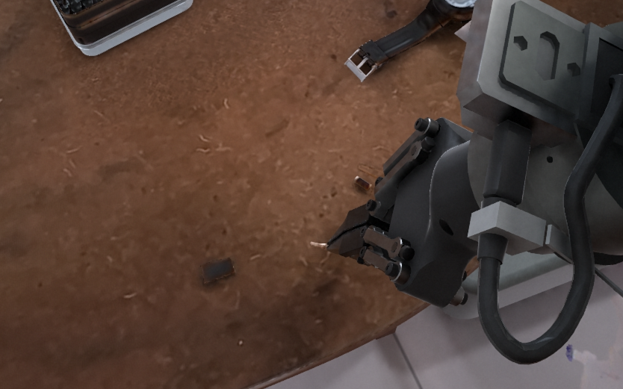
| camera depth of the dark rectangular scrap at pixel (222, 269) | 457 millimetres. |
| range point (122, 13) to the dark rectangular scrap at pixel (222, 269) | 196 millimetres. |
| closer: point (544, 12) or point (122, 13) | Point (544, 12). |
